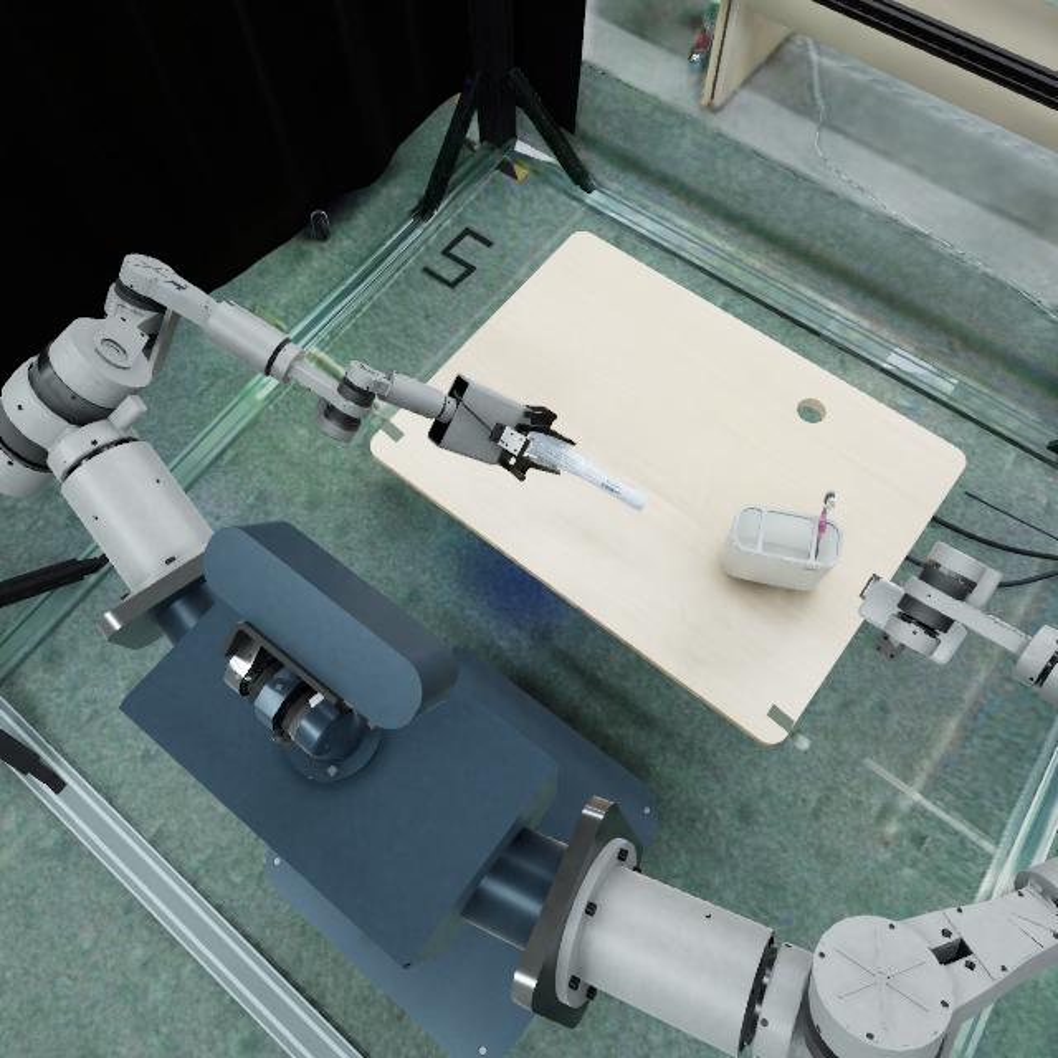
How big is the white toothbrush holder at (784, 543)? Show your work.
Physical span ≈ 15.9 cm
Edges: (727, 536), (839, 559)
Span in pixels = √((839 − 727)² + (559 − 536)²) = 114 px
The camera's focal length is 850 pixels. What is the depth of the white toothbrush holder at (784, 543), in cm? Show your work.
Distance = focal length × physical span / span in pixels = 850 × 15.9 / 114 = 118.6 cm
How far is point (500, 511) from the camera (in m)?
1.362
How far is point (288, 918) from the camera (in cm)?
166.6
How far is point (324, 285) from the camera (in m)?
2.303
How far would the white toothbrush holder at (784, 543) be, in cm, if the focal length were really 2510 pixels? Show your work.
Distance = focal length × physical span / span in pixels = 2510 × 15.9 / 114 = 350.1 cm
